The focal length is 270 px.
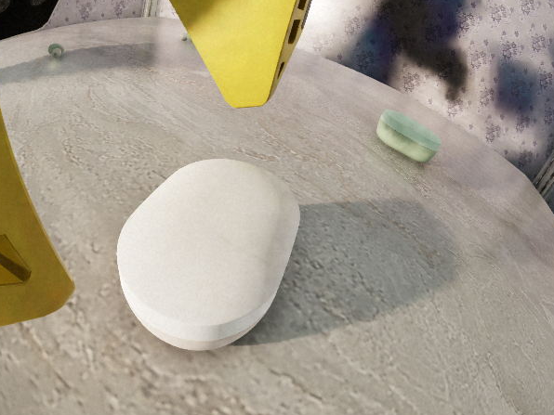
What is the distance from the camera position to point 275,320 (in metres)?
0.077

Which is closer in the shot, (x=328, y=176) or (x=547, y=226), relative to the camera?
(x=328, y=176)

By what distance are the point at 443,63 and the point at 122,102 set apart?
616 millimetres

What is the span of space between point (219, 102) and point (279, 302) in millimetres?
156

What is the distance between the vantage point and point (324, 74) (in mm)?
387

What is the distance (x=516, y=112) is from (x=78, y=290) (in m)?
0.753

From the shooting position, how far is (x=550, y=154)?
426mm

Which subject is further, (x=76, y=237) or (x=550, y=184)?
(x=550, y=184)

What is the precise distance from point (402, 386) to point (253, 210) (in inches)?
2.89

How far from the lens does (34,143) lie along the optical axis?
102 mm

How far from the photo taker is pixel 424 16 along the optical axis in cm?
43.0

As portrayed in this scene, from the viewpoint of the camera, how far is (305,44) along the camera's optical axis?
57.5 cm

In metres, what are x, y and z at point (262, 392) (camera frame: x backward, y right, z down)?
(-0.060, -0.003, 0.048)

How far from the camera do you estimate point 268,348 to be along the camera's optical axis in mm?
70

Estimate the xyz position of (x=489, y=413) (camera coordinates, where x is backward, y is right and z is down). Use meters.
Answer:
(-0.062, 0.084, 0.079)

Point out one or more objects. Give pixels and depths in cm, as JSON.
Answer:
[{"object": "white oval charging case", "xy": [237, 254], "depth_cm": 5.8}, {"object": "light green charging case", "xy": [417, 136], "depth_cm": 19.9}]

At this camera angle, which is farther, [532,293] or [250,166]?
[532,293]

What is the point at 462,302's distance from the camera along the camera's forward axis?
10.4 cm
